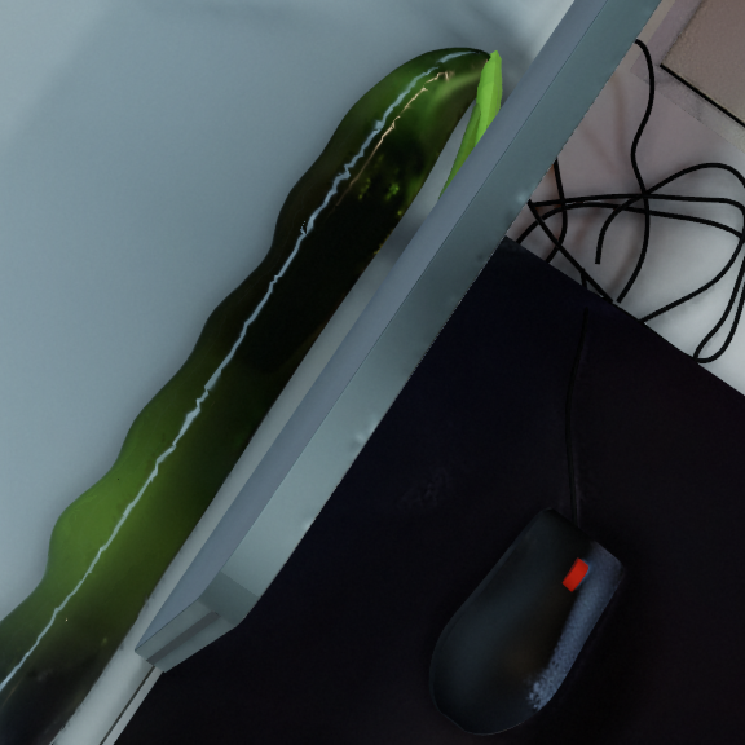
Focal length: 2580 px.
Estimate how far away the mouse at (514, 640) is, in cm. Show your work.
Real size ≈ 11.5 cm
Edges: (451, 720), (595, 540)
Size in the image = √((595 - 451)² + (720 - 540)²) = 231 px
Depth = focal length × real size / size in the image = 2580 × 11.5 / 231 = 128.4 cm
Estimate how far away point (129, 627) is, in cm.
125.5
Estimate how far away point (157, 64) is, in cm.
131.2
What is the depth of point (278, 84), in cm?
132.6
